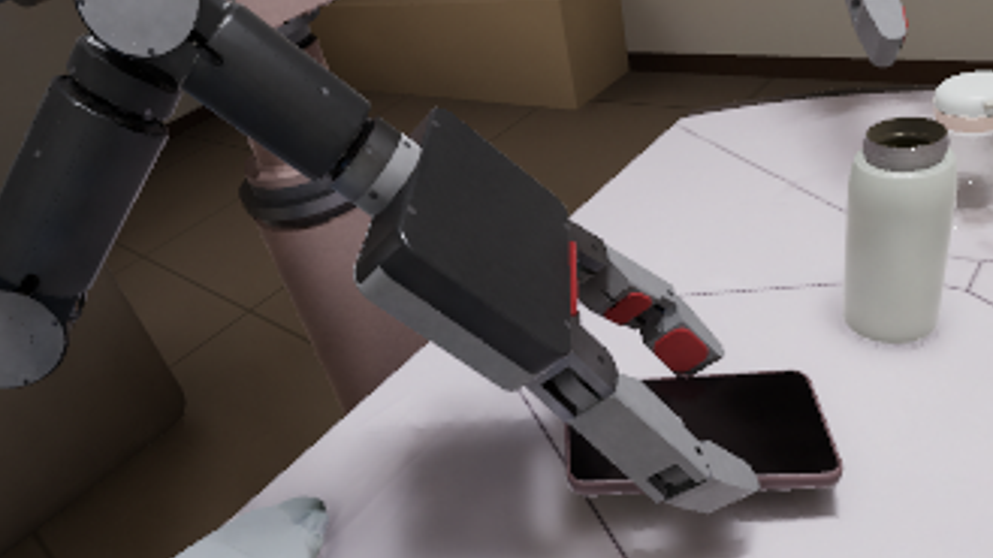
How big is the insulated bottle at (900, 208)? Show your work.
Physical size: about 16.7 cm
Edges: (894, 343), (905, 117)
Apparent size = sqrt((905 - 894)^2 + (343 - 117)^2) = 226 px
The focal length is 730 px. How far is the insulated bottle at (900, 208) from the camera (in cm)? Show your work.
Distance = focal length * physical size / apparent size = 730 * 16.7 / 226 = 53.9 cm
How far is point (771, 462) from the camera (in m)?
0.45
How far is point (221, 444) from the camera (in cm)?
181.5
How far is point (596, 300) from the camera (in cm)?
49.2
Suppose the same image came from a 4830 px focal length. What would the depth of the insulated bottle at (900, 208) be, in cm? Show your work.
Distance = focal length * physical size / apparent size = 4830 * 16.7 / 226 = 356.9 cm
